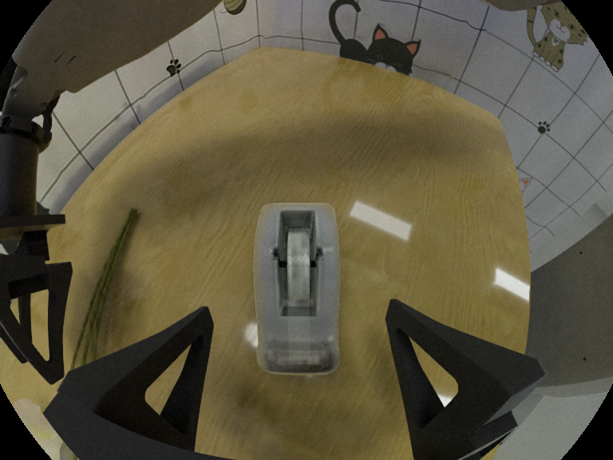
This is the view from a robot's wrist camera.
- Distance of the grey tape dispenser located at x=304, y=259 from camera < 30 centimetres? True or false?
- True
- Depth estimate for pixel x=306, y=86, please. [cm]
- 34.3 centimetres
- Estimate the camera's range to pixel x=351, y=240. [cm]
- 20.0 centimetres
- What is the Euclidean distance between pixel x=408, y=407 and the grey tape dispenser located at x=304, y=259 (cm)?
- 9.0 centimetres
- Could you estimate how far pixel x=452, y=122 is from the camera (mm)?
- 314 millimetres
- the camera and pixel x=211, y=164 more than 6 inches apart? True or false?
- True
